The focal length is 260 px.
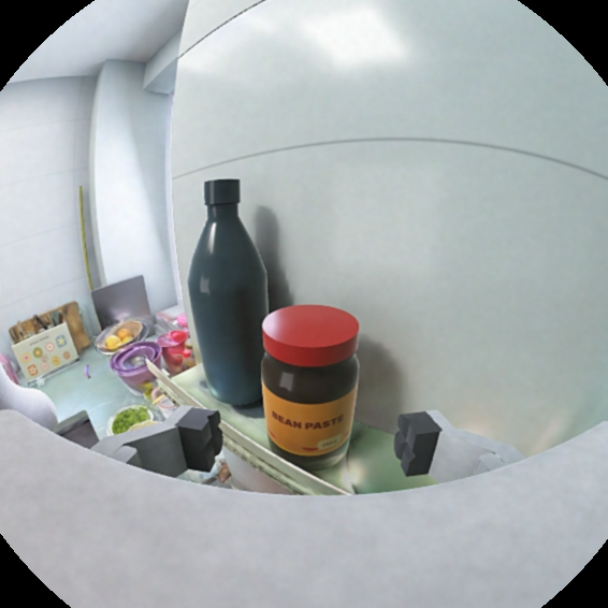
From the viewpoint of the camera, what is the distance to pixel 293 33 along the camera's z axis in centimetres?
14.0

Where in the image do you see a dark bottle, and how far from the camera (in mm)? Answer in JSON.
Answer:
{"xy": [217, 258], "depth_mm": 185}

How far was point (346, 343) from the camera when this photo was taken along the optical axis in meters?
0.133

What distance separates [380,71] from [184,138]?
0.814 ft

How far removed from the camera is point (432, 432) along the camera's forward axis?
66 mm

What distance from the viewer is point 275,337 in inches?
5.31

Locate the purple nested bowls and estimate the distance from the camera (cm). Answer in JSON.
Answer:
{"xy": [134, 377], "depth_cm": 78.3}

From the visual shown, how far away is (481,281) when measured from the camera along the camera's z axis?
13.7 cm

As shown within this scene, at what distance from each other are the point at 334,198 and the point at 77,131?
1621mm

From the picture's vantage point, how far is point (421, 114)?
4.86 inches

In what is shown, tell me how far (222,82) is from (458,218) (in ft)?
0.878

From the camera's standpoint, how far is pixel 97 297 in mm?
999

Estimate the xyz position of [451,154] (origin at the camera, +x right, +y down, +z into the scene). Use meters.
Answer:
(0.090, -0.093, 0.123)

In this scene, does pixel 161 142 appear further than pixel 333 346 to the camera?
Yes

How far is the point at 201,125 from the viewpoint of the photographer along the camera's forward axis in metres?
0.235

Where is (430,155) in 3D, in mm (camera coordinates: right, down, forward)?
(78, -94, 131)

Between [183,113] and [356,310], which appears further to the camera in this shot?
[183,113]

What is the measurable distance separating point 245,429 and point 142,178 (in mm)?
1413

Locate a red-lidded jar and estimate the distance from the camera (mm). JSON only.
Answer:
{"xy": [307, 378], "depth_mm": 134}

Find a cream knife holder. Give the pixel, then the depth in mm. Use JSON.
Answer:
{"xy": [52, 355], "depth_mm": 859}
